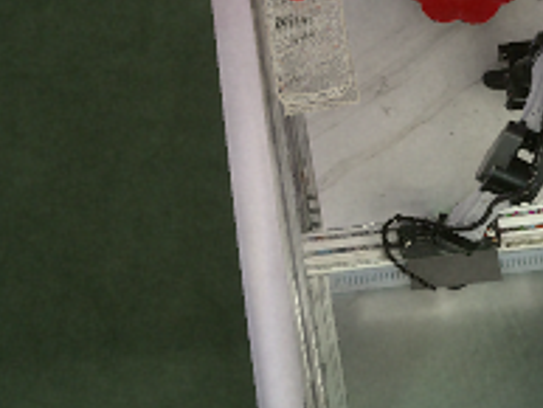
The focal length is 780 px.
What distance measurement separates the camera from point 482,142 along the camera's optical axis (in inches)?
66.86

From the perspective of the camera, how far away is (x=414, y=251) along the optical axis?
168.3 cm

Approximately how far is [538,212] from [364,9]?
1.831 ft

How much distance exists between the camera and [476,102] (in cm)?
169.9

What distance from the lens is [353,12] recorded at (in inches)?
67.80

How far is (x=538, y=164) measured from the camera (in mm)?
1272

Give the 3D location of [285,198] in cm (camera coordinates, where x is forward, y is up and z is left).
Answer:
(134.1, 1.2, -2.3)

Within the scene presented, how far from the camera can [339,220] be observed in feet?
5.658

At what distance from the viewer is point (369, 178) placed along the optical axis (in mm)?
1719

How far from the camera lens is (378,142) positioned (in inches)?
67.60

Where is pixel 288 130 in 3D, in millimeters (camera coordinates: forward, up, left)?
(1786, 170, -38)

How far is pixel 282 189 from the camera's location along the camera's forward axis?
1341 millimetres

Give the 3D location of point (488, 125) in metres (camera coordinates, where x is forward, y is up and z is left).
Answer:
(1.697, 0.171, -0.452)
